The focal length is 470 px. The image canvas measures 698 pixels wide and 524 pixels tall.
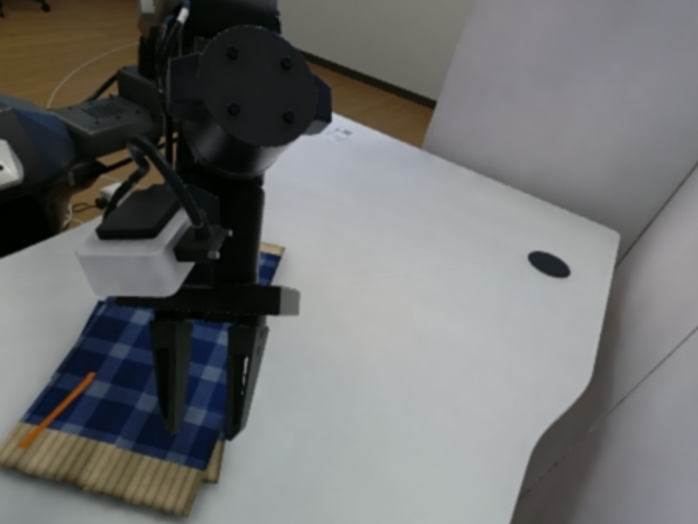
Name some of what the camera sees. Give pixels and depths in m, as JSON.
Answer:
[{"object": "cable cover", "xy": [558, 269], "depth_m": 0.659}]

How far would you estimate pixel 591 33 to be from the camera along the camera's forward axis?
0.72m

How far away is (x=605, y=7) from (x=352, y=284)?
547 millimetres

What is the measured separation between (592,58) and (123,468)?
31.66 inches

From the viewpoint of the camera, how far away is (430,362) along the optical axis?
46.8cm

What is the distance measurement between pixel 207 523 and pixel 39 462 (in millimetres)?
122

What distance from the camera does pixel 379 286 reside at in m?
0.55

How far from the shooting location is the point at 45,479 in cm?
29.7

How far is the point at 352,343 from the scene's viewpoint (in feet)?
1.52

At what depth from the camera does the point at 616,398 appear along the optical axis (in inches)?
21.93

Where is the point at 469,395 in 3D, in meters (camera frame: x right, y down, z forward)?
(0.113, 0.127, 0.446)

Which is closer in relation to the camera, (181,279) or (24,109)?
(181,279)

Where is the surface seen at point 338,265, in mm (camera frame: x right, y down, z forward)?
(-14, 6, 559)

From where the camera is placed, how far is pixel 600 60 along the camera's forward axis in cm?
73.3

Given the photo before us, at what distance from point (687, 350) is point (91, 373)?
53.2 cm

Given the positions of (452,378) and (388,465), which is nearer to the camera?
(388,465)

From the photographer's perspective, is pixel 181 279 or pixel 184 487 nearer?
pixel 181 279

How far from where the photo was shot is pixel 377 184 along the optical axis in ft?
2.45
